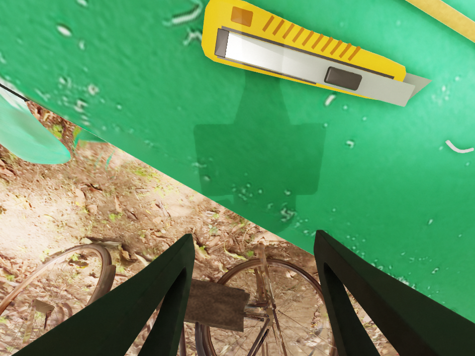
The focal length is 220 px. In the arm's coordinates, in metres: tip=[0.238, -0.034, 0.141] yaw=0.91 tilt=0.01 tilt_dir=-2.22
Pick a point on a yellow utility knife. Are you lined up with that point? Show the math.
Yellow utility knife: pixel (222, 35)
Going straight down, the gripper lands at: (252, 163)
Gap right in the image ≈ -0.018 m
Gap up in the image ≈ 0.093 m
Image right, in the arm's axes = (cos(yaw), sin(yaw)) = (cos(0.91), sin(0.91)) = (0.614, 0.790)
Image up, in the arm's axes = (-sin(yaw), cos(yaw)) = (-0.790, 0.614)
Move = gap right × image right + gap up × image up = -0.018 × (0.614, 0.790) + 0.093 × (-0.790, 0.614) = (-0.085, 0.043) m
Goal = tip + move = (0.238, -0.034) + (-0.085, 0.043) = (0.153, 0.009) m
Length of the move = √((-0.085)² + 0.043²) = 0.095 m
Lined up (within 0.02 m)? 0.095 ≥ 0.02, so no
